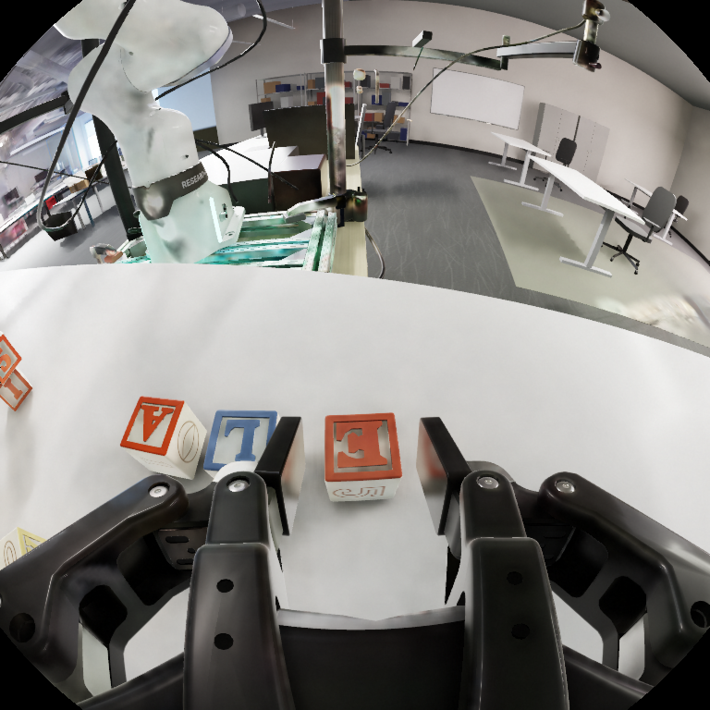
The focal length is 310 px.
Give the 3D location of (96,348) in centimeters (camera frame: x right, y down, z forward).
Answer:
(-21.8, -0.5, 19.6)

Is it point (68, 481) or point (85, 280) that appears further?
point (85, 280)

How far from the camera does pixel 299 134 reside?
0.90m

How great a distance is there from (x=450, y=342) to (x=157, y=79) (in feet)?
1.54

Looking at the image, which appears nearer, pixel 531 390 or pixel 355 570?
pixel 355 570

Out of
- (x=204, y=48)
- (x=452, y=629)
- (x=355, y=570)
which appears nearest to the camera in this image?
(x=452, y=629)

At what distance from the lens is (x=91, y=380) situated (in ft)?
0.57

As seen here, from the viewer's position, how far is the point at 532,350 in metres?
0.20

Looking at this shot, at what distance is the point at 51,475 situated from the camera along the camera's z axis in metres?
0.12

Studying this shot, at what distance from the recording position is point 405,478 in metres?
0.14

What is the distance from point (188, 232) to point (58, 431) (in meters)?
0.34

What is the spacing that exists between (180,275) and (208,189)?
23.2 cm

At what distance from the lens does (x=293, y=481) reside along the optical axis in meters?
0.09

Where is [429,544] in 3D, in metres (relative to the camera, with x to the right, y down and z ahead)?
(0.033, 0.084, 0.117)

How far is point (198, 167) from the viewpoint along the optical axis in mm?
352

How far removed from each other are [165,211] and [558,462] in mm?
511

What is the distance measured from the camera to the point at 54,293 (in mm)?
264

